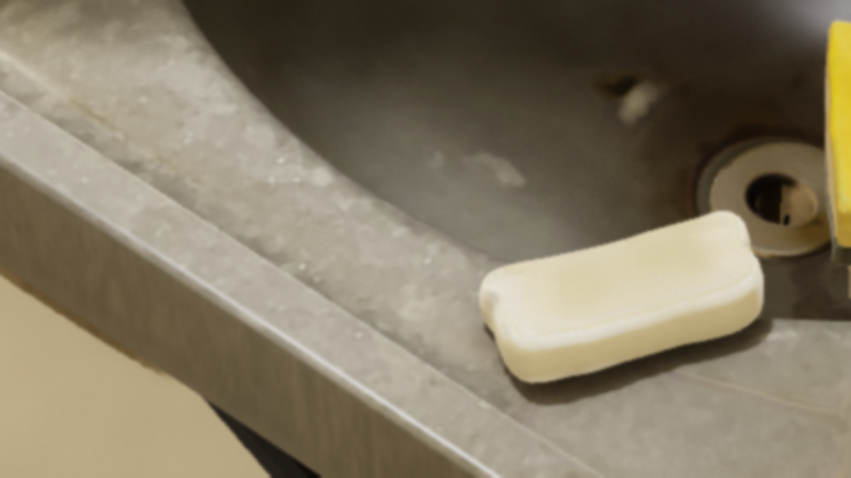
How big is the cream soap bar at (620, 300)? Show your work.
True size ≈ 8.6 cm
Endpoints: (493, 333), (760, 264)
Size in the image = √((760 - 493)² + (333 - 264)²) = 276 px
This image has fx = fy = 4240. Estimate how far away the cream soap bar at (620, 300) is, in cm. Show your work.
Distance = focal length · true size / size in the image = 4240 · 8.6 / 276 = 132.1 cm
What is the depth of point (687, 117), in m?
1.654
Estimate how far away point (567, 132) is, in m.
1.644
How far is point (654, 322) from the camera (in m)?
1.302
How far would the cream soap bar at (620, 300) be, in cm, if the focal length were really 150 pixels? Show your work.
Distance = focal length · true size / size in the image = 150 · 8.6 / 276 = 4.7 cm
